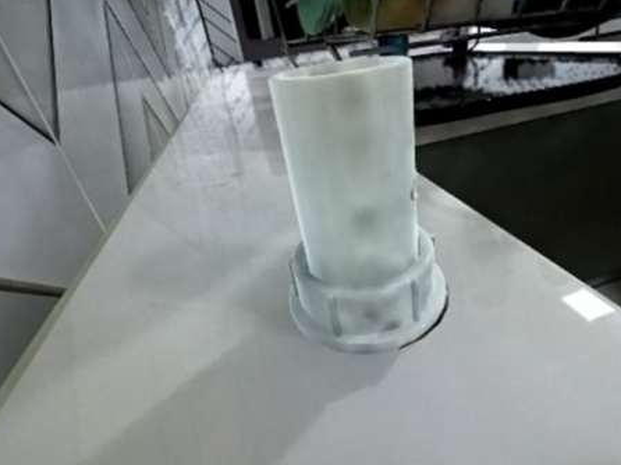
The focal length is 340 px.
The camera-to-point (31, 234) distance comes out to 11.5cm.
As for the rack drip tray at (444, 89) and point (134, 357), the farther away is the rack drip tray at (444, 89).
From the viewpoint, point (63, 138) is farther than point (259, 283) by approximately 3.5cm.
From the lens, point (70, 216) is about 13.8cm away.
